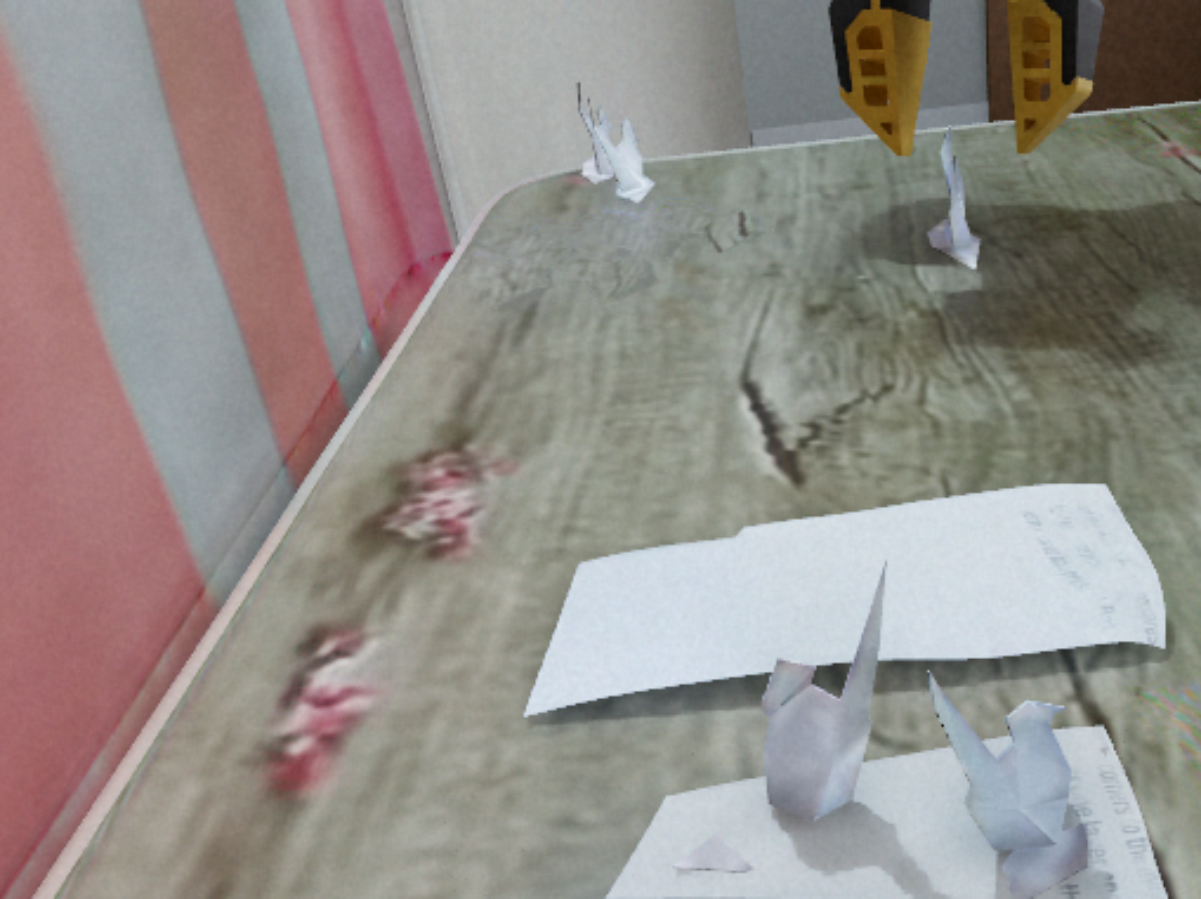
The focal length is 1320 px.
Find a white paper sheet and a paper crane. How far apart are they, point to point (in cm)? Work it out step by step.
White paper sheet: pixel (624, 631), depth ≈ 32.9 cm
Paper crane: pixel (947, 234), depth ≈ 56.3 cm
Offset across the image ≈ 18.6 cm
Depth offset = 56.3 − 32.9 = 23.4 cm
Distance = √(offset across the image² + depth offset²) = √(18.6² + 23.4²) = 29.9 cm
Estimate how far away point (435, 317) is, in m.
0.562
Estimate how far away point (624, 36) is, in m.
1.666
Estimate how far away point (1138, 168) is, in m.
0.633
